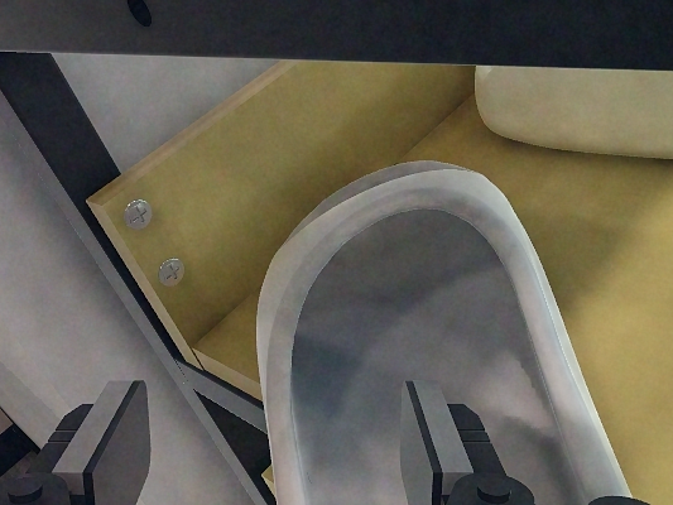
- Compare the depth of the spot at pixel (652, 354) and the spot at pixel (354, 130). Which is farther?
= spot at pixel (354, 130)
- Compare the depth of the spot at pixel (618, 251) and the spot at pixel (402, 130). Which is farther?
= spot at pixel (402, 130)
- Compare the depth of the spot at pixel (631, 269) and the spot at pixel (520, 215). Which is farther?
= spot at pixel (520, 215)
- Find the distance between the spot at pixel (456, 306) and the camera. Use cm.
= 26.4
